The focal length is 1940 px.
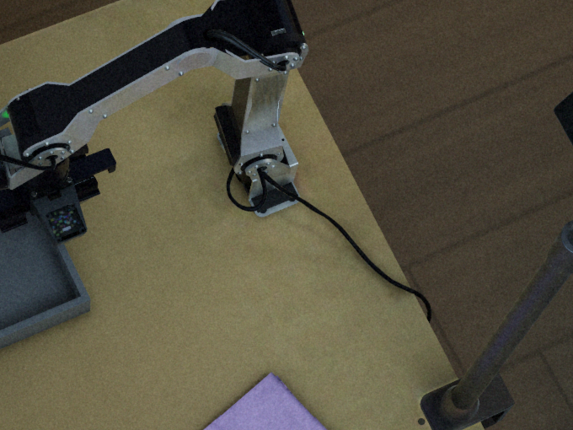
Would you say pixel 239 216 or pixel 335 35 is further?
pixel 335 35

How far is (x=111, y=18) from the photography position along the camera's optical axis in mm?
2298

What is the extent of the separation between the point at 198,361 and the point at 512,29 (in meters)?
1.159

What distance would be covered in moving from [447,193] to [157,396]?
3.193ft

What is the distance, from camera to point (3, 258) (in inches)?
85.42

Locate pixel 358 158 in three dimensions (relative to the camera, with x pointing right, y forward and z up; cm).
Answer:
(11.1, 300.1, 8.8)

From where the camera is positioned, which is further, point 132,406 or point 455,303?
point 455,303

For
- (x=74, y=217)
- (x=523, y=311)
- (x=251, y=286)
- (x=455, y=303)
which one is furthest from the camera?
(x=455, y=303)

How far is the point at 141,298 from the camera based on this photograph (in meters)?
2.174

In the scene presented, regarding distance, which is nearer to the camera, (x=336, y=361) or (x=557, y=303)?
(x=336, y=361)

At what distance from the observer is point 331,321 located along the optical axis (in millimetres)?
2189

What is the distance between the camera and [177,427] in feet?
6.970

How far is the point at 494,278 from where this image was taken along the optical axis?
2.952 metres

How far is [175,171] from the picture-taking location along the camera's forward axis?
223.5 centimetres

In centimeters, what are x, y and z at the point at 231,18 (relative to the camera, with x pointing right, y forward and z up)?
(-5.3, 188.0, 19.0)

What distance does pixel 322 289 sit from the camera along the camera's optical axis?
2.202 metres

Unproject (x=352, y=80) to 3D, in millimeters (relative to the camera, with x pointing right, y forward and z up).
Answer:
(104, 3049, 211)

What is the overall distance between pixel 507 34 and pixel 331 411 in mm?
1127

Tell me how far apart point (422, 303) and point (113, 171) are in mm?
913

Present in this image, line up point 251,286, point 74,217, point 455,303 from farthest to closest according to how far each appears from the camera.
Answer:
point 455,303, point 251,286, point 74,217

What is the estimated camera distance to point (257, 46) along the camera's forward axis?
187.4 centimetres

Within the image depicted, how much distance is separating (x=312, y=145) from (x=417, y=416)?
0.343 meters

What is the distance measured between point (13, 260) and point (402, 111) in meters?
1.018
